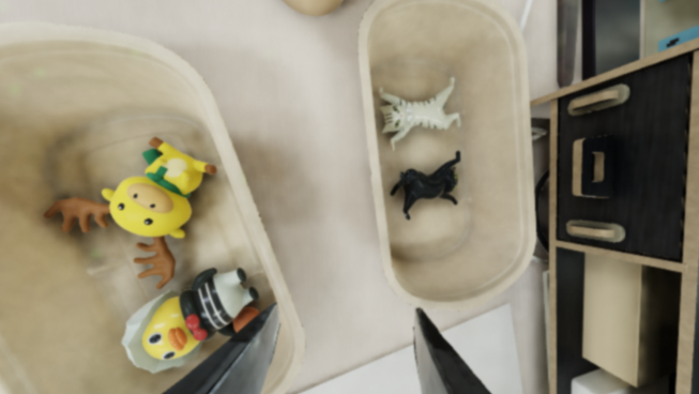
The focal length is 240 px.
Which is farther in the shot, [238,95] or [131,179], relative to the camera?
[238,95]

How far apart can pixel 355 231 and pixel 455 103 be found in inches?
5.13

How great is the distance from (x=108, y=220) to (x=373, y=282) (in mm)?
166

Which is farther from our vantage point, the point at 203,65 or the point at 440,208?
the point at 440,208

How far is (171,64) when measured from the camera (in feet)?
0.358

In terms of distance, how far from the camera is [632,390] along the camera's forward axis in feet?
0.536

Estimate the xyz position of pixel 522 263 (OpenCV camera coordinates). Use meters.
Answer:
(0.118, 0.046, 0.154)

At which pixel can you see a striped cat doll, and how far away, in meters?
[404,112], 0.164 meters

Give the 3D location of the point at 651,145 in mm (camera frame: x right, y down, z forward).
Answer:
(162, -27, 121)

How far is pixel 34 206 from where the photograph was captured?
0.420 feet

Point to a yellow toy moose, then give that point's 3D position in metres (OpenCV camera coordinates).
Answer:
(151,194), at (-0.095, 0.000, 0.124)

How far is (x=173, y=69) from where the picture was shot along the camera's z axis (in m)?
0.110

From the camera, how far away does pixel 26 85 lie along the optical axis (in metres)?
0.112

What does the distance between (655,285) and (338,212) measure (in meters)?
0.218

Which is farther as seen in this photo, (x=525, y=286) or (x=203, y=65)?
(x=525, y=286)

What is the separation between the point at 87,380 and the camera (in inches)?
4.77

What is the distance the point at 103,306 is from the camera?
0.459 ft

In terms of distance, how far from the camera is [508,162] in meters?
0.162

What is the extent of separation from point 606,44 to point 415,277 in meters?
0.284
